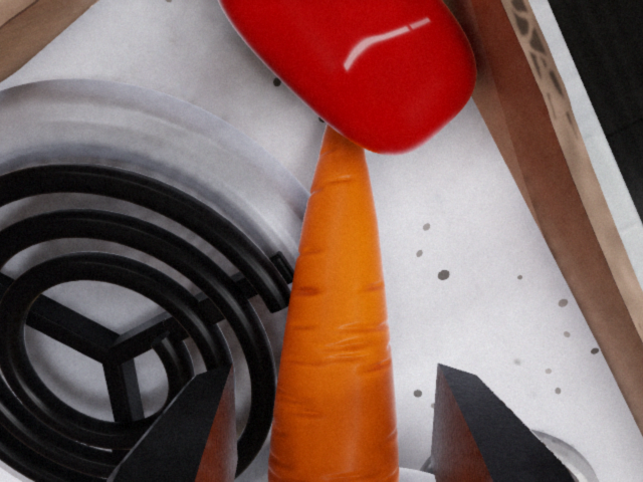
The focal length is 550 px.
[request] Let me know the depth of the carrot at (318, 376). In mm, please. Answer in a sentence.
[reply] As far as I can tell, the carrot at (318, 376) is 113 millimeters from the camera.
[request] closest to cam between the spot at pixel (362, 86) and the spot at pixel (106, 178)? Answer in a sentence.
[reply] Looking at the spot at pixel (362, 86) and the spot at pixel (106, 178), what sits nearer the lens is the spot at pixel (362, 86).
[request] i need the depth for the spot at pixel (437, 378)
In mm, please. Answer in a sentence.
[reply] The camera sees the spot at pixel (437, 378) at a depth of 119 millimeters.
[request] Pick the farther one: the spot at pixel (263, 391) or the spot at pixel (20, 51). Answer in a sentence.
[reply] Of the spot at pixel (263, 391) and the spot at pixel (20, 51), the one sitting further away is the spot at pixel (263, 391).
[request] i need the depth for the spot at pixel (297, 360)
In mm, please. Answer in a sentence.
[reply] The distance from the camera to the spot at pixel (297, 360) is 117 millimeters.
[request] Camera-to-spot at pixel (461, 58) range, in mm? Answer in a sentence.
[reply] Measured from the camera, the spot at pixel (461, 58) is 99 millimeters away.
